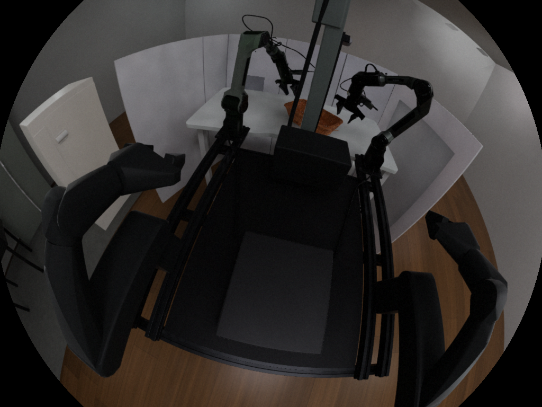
Give the depth of the point at (267,272) relative to the camera.
[a] 41.0 cm
[b] 61.1 cm
[a]
I'm wondering how far the point at (267,272) is from the point at (385,371).
[a] 28.4 cm
[b] 45.0 cm
[b]
Camera-to-point at (385,371) range?
[a] 14.8 cm
[b] 30.6 cm
[b]
What's the straight distance from the point at (210,259) over to the point at (316,306)?
[a] 7.3 cm
[b] 29.3 cm
[c] 11.6 cm
[d] 18.5 cm
[b]
